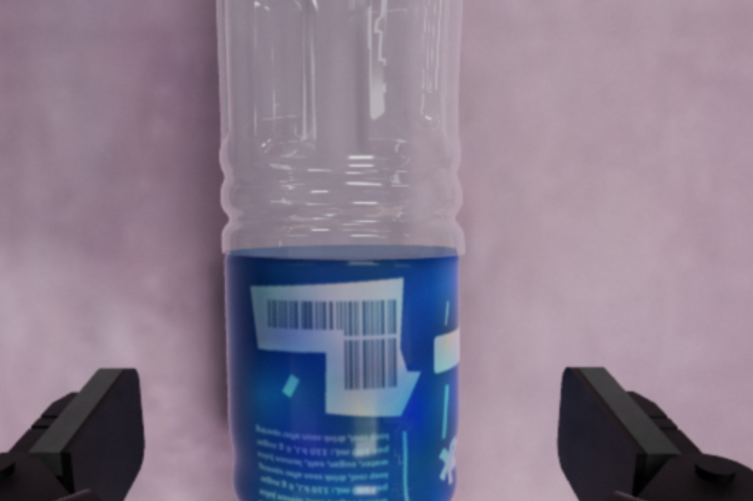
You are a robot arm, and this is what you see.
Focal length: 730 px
you're the gripper. is the clear plastic bottle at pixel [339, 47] less than 0.05 m from your fingertips? Yes or no? No
Figure out the distance from the fingertips to the spot at pixel [397, 298]. (Unit: m) Leave out the unit. 0.028
quick check: the spot at pixel [551, 33] left or right of the tool tip right
how much to nudge the hand left or right for the spot at pixel [564, 121]
(Unit: m) Leave out the unit. Use signs: + is right. 0.066
What is the up/down distance the TCP must travel in the tool frame to align with the spot at pixel [551, 33], in m? Leave out the unit. Count up as positive. 0.079
How much further along its pointing direction must the tool tip go to reach the level of the spot at pixel [564, 121], in m? Leave out the unit. 0.088
